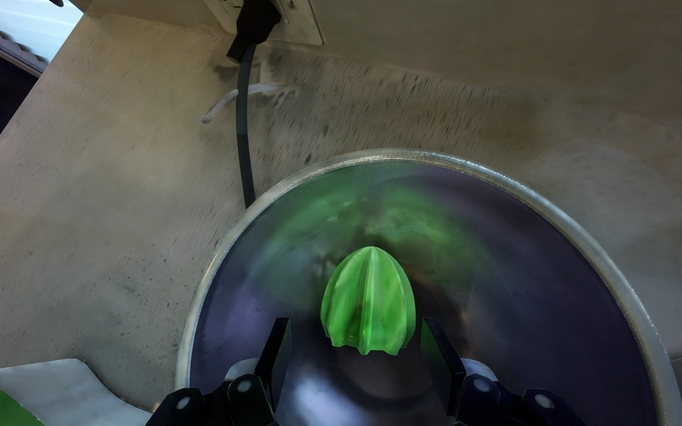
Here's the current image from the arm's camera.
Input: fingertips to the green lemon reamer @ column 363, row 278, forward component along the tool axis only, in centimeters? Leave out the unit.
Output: 1.0
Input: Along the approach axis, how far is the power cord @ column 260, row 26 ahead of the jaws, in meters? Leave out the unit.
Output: 0.111
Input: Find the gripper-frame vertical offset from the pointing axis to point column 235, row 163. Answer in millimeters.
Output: 79 up
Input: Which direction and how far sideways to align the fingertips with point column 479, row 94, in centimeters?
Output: 10.4 right
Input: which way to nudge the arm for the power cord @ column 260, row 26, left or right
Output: left
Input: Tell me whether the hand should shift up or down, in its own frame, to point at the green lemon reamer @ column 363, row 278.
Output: up
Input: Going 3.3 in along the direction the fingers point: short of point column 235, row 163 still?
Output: Yes.
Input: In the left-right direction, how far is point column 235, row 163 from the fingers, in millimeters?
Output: 107 left
